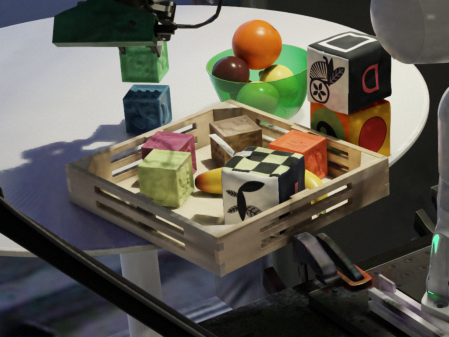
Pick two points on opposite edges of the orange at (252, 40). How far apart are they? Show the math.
Actual size ≈ 7.1 cm
Edge pixels: (238, 28), (276, 60)
Size in pixels = √((276 − 238)² + (60 − 28)²) = 50 px
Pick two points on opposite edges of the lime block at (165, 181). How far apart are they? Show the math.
Actual size ≈ 7.4 cm
Edge pixels: (163, 205), (168, 150)
Size in pixels = √((168 − 163)² + (205 − 150)²) = 55 px
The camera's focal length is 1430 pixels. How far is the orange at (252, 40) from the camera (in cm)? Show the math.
Distance = focal length × actual size / size in pixels = 1430 × 7.1 / 50 = 203.1 cm
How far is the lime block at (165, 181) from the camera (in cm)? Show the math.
Distance = focal length × actual size / size in pixels = 1430 × 7.4 / 55 = 192.4 cm
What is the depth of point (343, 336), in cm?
158.3
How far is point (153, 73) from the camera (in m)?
1.970
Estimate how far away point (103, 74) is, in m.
2.258
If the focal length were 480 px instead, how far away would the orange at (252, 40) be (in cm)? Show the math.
Distance = focal length × actual size / size in pixels = 480 × 7.1 / 50 = 68.2 cm
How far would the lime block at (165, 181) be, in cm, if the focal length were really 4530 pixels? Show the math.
Distance = focal length × actual size / size in pixels = 4530 × 7.4 / 55 = 609.5 cm
